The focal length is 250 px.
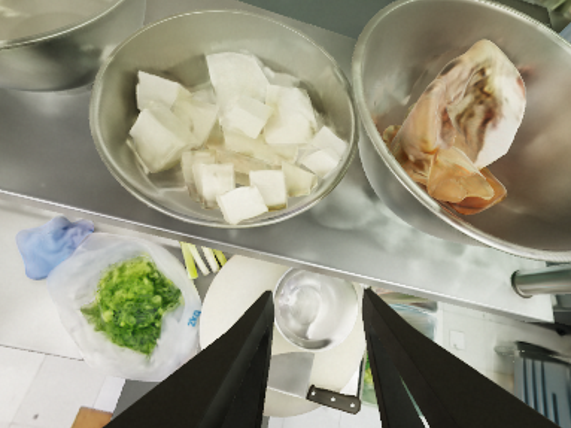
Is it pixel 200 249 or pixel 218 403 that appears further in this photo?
pixel 200 249

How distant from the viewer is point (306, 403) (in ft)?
1.55

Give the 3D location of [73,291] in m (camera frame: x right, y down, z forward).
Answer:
(-0.470, 0.178, 0.598)

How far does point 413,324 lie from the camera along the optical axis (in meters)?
0.96

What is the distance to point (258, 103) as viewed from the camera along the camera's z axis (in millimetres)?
186

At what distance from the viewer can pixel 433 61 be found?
250 mm

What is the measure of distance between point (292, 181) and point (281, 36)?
0.407 ft

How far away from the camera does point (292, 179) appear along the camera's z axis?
177mm

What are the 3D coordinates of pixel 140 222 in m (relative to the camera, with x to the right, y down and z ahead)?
(-0.118, 0.009, 0.219)

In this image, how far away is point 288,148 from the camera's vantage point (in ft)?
0.64

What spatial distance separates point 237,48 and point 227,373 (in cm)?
24.1

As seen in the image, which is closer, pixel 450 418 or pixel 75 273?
pixel 450 418

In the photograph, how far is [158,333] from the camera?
0.59 meters

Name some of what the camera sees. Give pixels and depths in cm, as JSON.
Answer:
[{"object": "steel knife", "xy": [289, 366], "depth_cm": 49.2}, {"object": "tofu cube", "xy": [254, 111], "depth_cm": 18.1}]

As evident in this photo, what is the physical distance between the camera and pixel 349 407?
1.483ft

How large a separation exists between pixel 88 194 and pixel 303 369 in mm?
472

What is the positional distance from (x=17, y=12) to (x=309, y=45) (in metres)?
0.30

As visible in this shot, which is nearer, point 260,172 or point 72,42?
point 260,172
